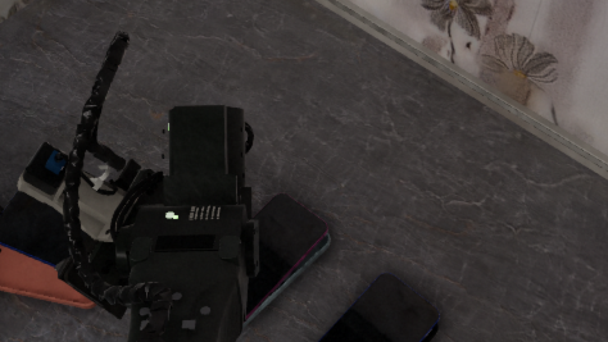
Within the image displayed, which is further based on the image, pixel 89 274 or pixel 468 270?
pixel 468 270

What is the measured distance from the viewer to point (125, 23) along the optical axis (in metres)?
0.940

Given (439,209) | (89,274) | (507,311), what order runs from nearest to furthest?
(89,274) → (507,311) → (439,209)

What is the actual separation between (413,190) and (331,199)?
9.1 cm

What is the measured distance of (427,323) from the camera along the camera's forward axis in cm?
68.7

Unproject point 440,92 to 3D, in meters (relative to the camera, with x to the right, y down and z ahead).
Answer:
(0.164, -0.094, 0.865)

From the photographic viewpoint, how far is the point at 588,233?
759 millimetres

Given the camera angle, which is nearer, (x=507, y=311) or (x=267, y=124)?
(x=507, y=311)

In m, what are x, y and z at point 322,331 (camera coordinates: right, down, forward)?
(0.018, 0.158, 0.704)

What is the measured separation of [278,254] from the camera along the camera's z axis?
28.71 inches

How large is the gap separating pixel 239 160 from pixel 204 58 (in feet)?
1.386

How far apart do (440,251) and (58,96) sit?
0.499 m

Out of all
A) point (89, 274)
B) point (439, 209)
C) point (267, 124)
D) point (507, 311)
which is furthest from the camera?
point (267, 124)

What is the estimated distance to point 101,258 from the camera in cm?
54.7

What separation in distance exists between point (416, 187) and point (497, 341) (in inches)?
7.30

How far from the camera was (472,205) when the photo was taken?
77.9 centimetres

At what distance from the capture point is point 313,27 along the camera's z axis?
0.929 m

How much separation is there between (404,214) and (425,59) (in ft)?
0.805

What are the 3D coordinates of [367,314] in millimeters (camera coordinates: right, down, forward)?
(61, 139, 693)

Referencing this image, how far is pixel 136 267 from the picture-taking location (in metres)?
0.396

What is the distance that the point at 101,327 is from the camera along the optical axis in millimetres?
708

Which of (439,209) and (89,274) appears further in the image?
(439,209)

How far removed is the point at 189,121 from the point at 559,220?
1.504 ft
